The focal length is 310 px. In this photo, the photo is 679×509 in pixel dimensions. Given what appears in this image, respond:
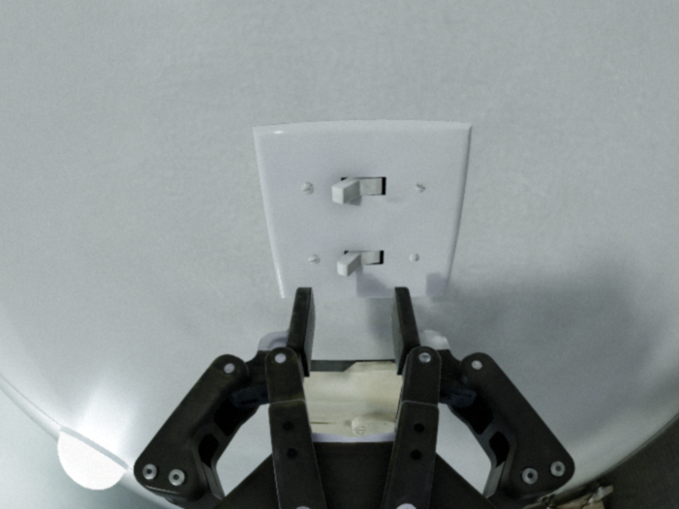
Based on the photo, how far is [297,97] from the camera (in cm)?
14.1

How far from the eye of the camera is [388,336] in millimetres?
232

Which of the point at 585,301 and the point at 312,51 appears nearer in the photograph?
the point at 312,51

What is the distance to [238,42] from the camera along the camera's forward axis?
0.125 m

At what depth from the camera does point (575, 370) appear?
0.266 meters

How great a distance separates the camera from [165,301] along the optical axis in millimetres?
224

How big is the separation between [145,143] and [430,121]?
16.1 centimetres

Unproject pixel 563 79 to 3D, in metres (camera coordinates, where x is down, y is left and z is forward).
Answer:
(-0.096, -0.122, 0.122)

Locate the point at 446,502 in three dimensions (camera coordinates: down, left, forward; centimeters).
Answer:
(6.8, -2.8, 6.3)

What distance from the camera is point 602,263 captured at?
0.612ft

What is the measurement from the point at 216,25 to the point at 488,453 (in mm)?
223

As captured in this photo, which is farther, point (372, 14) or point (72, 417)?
point (72, 417)

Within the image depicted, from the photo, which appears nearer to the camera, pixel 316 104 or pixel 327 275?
pixel 316 104

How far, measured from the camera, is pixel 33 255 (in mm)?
209

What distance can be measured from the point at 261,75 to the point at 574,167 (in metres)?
0.187

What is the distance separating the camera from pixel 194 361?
0.876 feet

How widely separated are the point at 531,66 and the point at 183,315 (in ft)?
0.960
